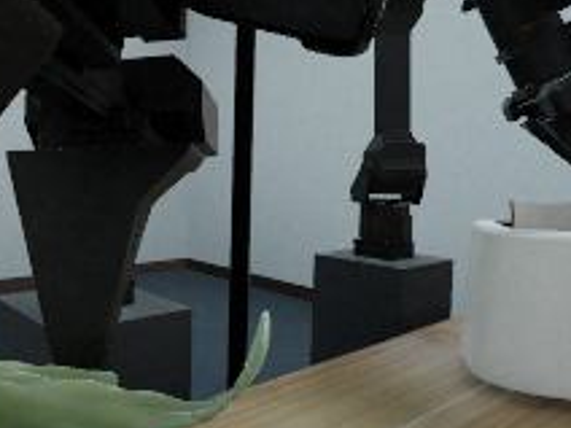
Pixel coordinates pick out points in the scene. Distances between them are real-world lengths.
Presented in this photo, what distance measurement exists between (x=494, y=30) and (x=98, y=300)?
21.92 inches

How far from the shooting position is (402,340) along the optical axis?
2.296 ft

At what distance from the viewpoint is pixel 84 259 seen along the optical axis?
145mm

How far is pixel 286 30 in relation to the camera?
132 mm

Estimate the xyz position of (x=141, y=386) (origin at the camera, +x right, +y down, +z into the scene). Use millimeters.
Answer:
(-130, 152, 463)

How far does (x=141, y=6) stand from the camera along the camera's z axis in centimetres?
11.8

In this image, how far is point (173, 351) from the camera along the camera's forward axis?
48.8 centimetres

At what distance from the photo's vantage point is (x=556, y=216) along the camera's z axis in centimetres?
61.3

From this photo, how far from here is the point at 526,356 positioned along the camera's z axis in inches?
21.61

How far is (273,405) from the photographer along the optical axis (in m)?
0.479

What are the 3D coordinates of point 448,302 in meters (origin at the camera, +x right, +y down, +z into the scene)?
(0.219, 0.128, 0.883)

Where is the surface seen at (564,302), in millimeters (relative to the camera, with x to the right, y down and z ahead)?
(224, 75, 542)

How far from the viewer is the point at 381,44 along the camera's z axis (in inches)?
32.80
